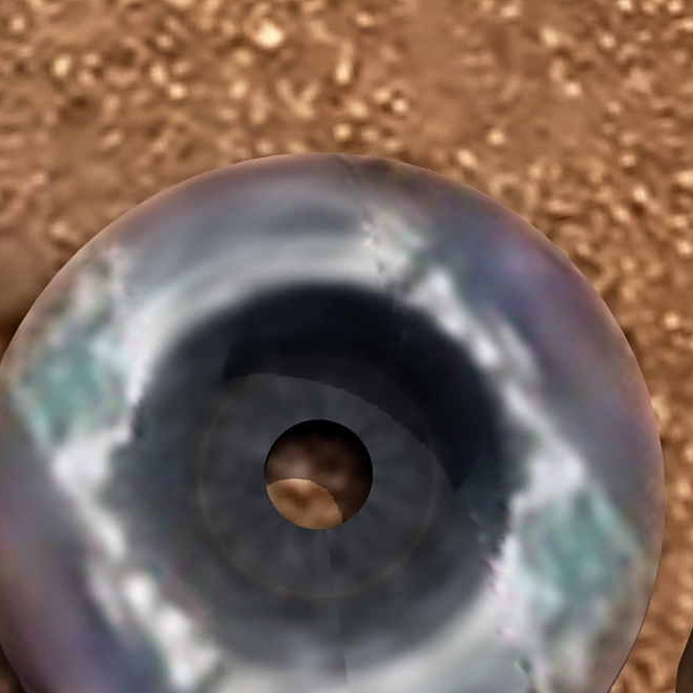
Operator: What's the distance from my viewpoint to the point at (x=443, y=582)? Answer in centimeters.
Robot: Approx. 10.6cm.
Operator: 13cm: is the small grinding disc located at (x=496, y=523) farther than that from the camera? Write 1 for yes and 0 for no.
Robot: 0
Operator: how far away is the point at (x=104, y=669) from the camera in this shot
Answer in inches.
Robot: Approx. 3.9in.
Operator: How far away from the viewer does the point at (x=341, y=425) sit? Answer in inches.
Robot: Approx. 4.5in.
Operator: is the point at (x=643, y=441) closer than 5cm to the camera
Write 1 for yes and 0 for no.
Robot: 0
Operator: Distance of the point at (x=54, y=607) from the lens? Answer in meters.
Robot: Approx. 0.100m.
